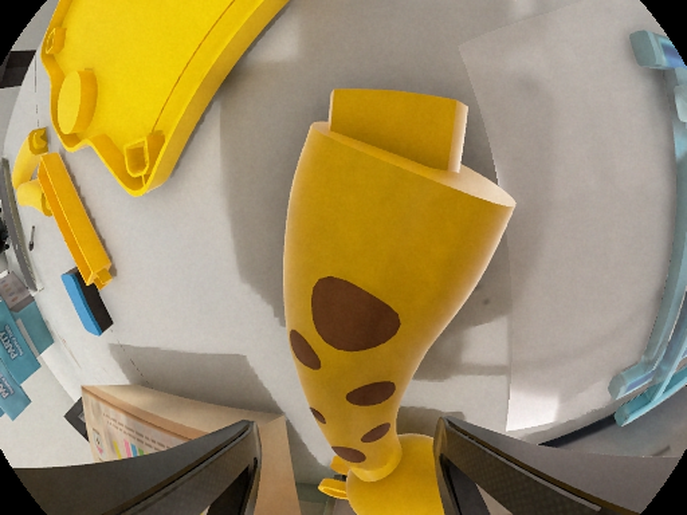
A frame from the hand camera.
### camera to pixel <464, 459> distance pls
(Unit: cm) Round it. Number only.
4

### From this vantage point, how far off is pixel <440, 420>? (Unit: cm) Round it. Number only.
6

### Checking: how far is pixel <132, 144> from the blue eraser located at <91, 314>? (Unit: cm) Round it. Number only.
14

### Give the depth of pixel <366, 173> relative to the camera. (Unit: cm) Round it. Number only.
3

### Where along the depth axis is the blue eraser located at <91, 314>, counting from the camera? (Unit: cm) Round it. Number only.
13

